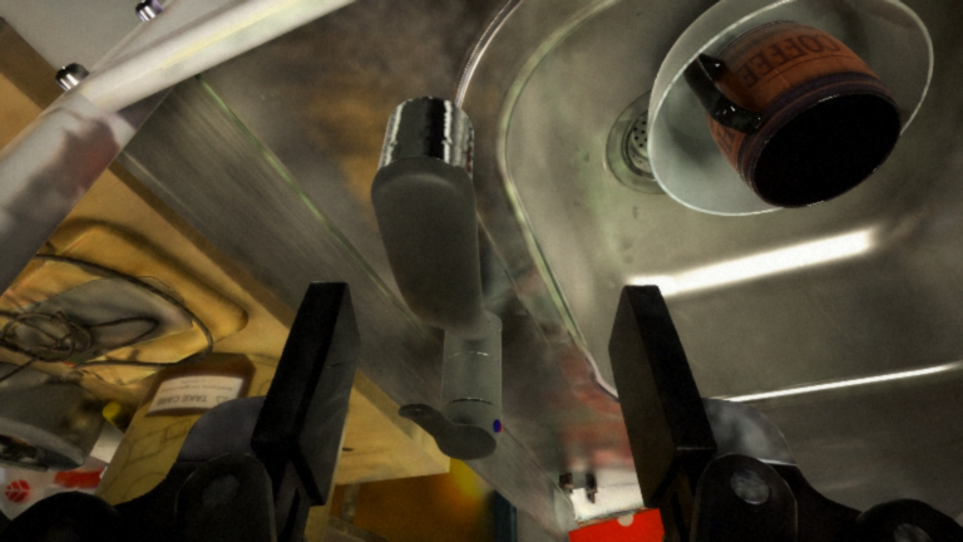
Does the extended centerline of the gripper come within 4 cm of the faucet? -> Yes.
How much left-right adjustment before the fingers are lined up with the brown mug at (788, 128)? -> It comes to 24.1 cm right.
Fingertips to the tap lever, what's the distance? -> My estimate: 22.3 cm.
Going 8.7 cm along the direction the fingers point: short of the surface at (399, 94) still? -> Yes.
How far do the fingertips need to slide left or right to match up with the surface at (216, 88)? -> About 13.2 cm left, I think.
